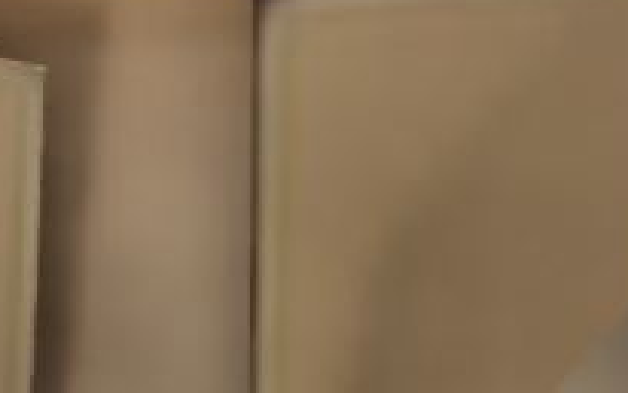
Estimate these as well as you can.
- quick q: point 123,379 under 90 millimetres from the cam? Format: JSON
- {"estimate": false}
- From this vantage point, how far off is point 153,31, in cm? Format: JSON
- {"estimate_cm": 12.7}
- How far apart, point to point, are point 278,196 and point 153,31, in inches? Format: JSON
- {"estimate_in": 0.7}
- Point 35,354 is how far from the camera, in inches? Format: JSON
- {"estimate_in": 5.2}
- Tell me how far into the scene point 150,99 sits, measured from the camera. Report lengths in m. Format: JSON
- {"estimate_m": 0.128}
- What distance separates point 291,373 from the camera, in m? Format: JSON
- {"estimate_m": 0.127}
